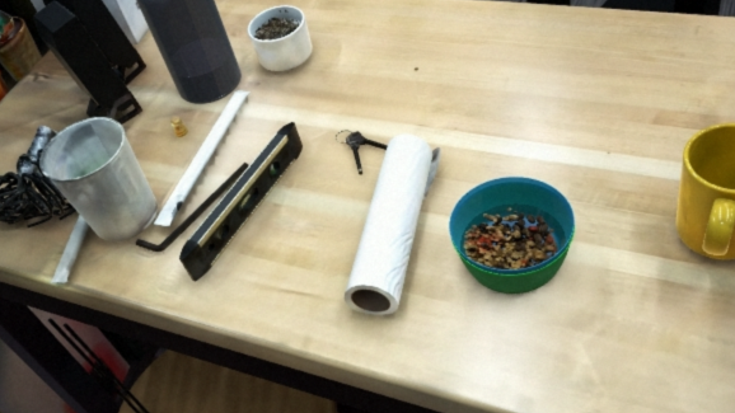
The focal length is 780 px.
> Which of the white pot at (299, 46) or the white roll at (410, 184) is the shorter distance from the camera?
The white roll
> I want to know how far the white pot at (299, 46) is from the dark water bottle at (199, 29).
140 millimetres
> Range to pixel (176, 317)?
827 millimetres
> distance camera the dark spirit level at (279, 151)
919 millimetres
> Straight-line distance, the speaker at (55, 20) to pixel (628, 177)?
703 millimetres
